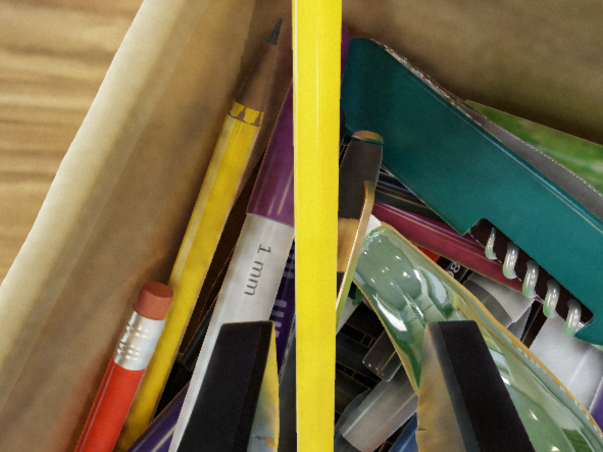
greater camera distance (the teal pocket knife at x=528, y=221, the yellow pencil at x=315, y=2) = the teal pocket knife
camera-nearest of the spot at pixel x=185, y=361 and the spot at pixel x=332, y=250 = the spot at pixel x=332, y=250
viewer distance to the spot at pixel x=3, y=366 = 74 millimetres
